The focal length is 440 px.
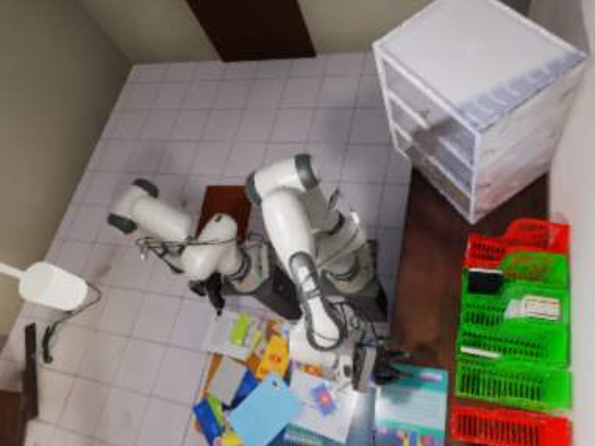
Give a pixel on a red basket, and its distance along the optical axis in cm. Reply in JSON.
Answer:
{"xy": [561, 245], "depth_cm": 118.3}

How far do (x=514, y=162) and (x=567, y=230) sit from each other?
259 millimetres

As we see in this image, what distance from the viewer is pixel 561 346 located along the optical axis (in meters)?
1.057

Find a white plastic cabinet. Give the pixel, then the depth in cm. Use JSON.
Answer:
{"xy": [486, 70], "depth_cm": 112.4}

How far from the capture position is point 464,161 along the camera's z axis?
1225mm

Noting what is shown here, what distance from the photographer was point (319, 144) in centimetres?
297.6

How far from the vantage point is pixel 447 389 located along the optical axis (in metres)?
1.314

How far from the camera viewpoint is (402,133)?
153.4 cm

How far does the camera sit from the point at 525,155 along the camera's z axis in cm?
128.8

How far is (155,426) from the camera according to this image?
2491 mm

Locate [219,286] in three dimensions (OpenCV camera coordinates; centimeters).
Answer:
(-33.5, 27.3, 191.5)

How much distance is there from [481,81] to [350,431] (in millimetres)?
1185

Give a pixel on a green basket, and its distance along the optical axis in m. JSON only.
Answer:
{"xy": [553, 356], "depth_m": 1.134}

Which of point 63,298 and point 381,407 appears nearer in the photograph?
point 63,298

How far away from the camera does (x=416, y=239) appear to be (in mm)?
1542

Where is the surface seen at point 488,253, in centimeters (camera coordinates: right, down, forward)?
(63.2, 10.1, 144.2)

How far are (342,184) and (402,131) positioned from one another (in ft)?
4.155

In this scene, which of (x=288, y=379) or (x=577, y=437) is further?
(x=288, y=379)

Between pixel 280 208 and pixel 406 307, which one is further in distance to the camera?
pixel 406 307

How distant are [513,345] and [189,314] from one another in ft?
6.365
